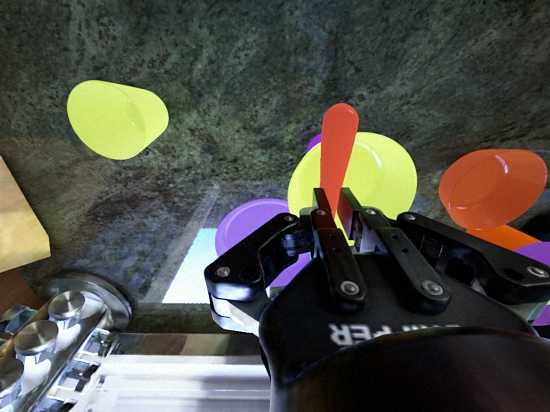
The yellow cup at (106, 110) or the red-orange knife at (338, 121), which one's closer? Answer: the red-orange knife
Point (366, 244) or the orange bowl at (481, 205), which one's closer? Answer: point (366, 244)
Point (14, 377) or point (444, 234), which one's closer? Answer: point (444, 234)
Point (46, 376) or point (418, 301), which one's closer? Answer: point (418, 301)
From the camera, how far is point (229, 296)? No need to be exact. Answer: 8 centimeters
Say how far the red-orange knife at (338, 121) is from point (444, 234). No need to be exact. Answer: 8 centimeters
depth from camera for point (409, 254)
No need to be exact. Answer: 9 centimeters
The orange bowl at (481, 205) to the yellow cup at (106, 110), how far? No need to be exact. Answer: 55 centimeters
